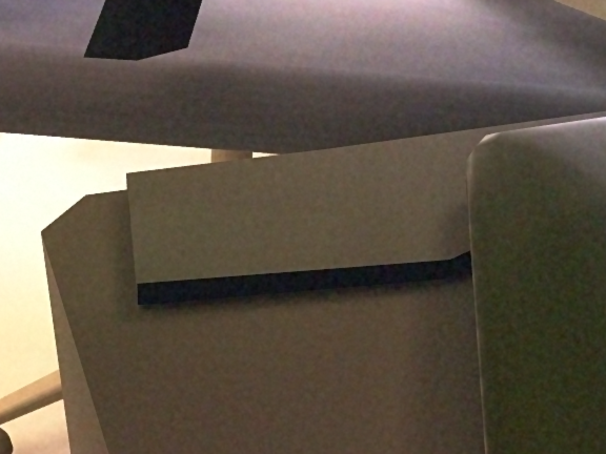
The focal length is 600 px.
Give the 3D distance separating the point at column 328, row 189 and the point at column 506, row 235.

5.7 cm.

Give the 3D distance separating the point at column 601, row 359 and the point at column 554, row 157.

5.5 cm.

Give the 3D distance separating the point at column 370, row 232 and the point at column 367, row 267.

1.3 cm.

Quick one: depth of the point at column 370, row 232?

12.9 cm.

I'd like to know which is nearer the camera: the point at column 601, row 359 or the point at column 506, row 235.

The point at column 601, row 359.

What margin of depth does the point at column 328, row 189 have over the point at column 554, row 157?

3.4 cm.

